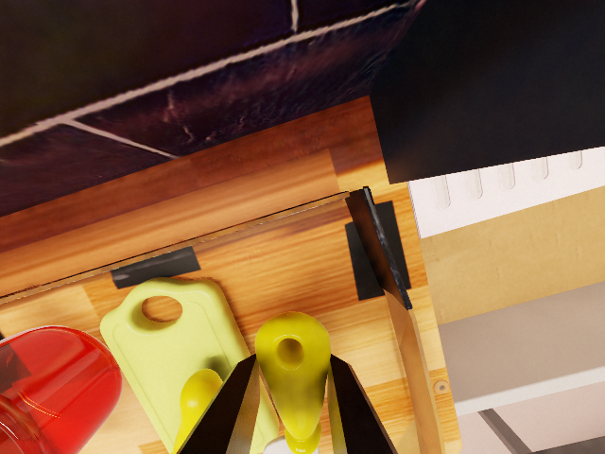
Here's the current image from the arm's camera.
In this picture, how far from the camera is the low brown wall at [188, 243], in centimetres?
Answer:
Somewhere near 8.9 centimetres.
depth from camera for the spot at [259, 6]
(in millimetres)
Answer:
Roughly 40 millimetres.
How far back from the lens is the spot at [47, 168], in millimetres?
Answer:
The camera is 74 millimetres from the spot at [47, 168].
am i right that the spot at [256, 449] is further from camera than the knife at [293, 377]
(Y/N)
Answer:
Y
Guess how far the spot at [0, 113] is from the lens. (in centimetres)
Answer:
That's 4.6 centimetres.
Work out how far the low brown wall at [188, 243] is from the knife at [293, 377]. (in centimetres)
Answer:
I'd say 7.6 centimetres.
